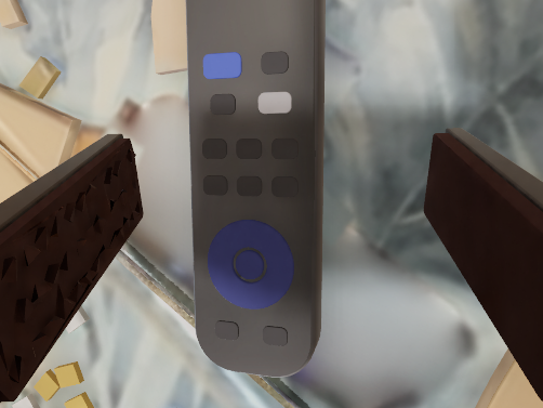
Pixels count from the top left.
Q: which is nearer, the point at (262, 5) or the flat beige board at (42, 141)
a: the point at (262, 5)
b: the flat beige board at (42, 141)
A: a
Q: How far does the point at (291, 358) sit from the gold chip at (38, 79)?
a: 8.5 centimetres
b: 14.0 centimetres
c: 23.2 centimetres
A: b
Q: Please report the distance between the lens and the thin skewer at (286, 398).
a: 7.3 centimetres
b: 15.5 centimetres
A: b
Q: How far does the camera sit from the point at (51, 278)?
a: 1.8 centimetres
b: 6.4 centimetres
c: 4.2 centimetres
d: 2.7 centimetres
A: b
